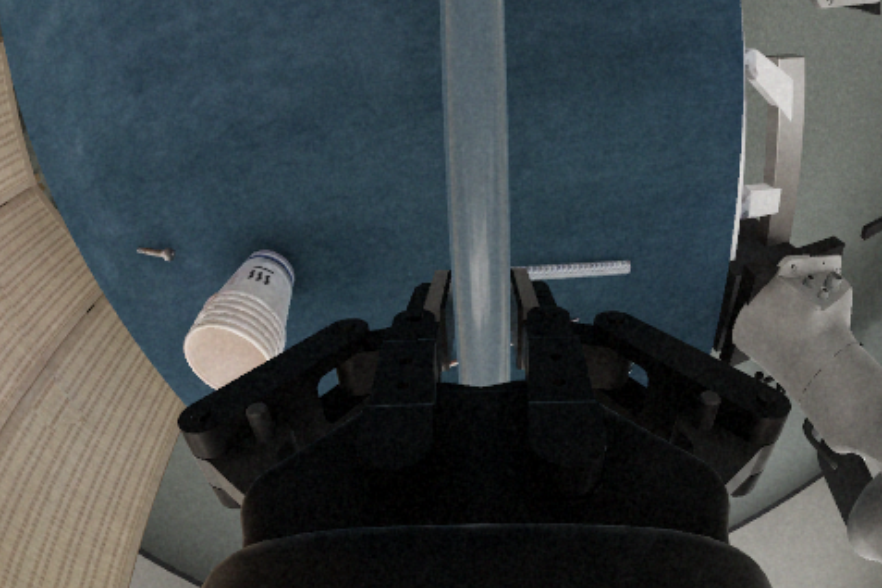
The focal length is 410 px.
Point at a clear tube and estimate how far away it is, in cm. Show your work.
Location: (465, 137)
Opposite edges: (445, 149), (508, 147)
Size in pixels = √((508 - 445)² + (149 - 147)²) = 63 px
Physical size ≈ 2.0 cm
Distance = focal length · physical size / size in pixels = 410 · 2.0 / 63 = 13.0 cm
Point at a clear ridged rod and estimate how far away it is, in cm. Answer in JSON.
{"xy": [553, 269], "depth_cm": 39.4}
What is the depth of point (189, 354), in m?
0.249
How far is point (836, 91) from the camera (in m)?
1.146
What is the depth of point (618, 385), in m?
0.108
